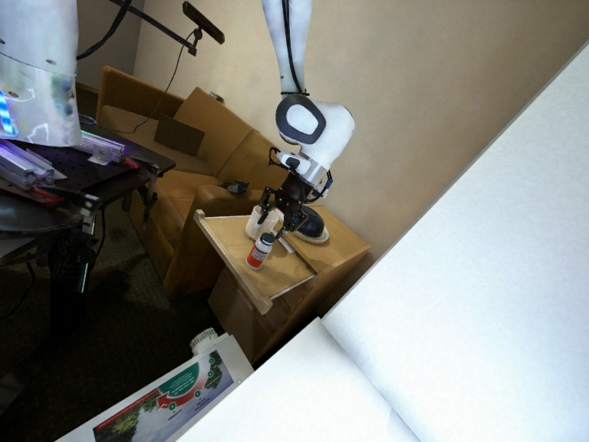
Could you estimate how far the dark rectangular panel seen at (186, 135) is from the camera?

about 58.7 inches

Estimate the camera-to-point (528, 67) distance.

about 30.6 inches

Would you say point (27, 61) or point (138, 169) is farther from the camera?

point (138, 169)

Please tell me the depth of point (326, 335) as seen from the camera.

about 16.9 inches

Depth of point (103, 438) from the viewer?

about 11.5 inches

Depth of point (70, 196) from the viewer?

about 15.5 inches

